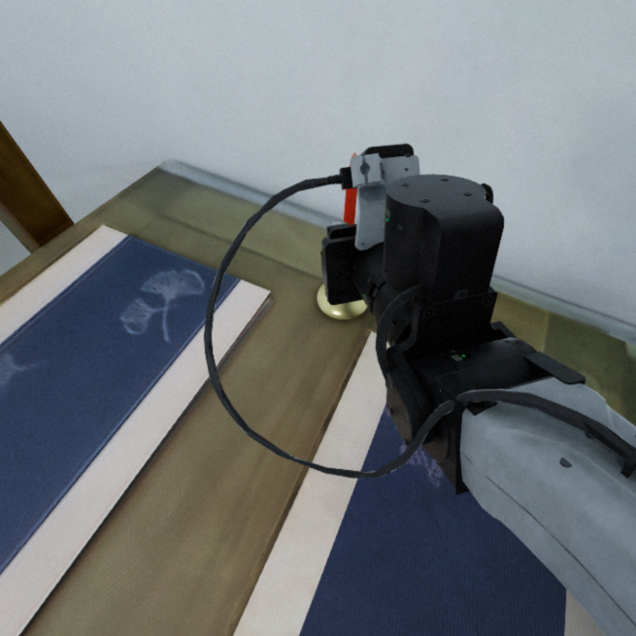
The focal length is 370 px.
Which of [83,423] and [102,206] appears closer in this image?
[83,423]

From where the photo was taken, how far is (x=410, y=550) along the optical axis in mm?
336

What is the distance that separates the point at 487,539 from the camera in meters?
0.34

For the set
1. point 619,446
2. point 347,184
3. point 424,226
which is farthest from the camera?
point 347,184

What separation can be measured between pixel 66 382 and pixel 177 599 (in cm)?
25.9

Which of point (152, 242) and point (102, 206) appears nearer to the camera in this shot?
point (152, 242)

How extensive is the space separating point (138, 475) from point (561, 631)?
40.3 centimetres

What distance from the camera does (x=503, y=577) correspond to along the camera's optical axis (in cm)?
32.3

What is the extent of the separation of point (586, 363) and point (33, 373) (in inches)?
26.11

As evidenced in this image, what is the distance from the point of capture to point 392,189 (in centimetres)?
21.3

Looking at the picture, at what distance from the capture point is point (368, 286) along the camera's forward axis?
0.29m

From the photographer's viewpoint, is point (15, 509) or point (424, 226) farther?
point (15, 509)

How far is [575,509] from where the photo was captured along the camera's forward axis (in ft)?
0.39

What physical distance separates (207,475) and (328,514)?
12.7 cm

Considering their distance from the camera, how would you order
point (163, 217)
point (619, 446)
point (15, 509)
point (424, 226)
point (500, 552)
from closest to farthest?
point (619, 446) < point (424, 226) < point (500, 552) < point (15, 509) < point (163, 217)

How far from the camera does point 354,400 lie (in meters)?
0.42

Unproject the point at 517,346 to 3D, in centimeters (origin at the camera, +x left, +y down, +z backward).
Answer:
(-11.3, 1.6, -20.3)

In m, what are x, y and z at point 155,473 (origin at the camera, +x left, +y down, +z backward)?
(0.161, 0.155, -0.384)

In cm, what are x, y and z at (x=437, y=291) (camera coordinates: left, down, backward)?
(-6.6, -1.5, -19.9)

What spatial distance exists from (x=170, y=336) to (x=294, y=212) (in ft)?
0.94

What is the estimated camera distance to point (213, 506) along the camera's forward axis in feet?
1.20

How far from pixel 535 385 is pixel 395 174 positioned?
0.19m

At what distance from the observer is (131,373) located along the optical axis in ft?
1.45
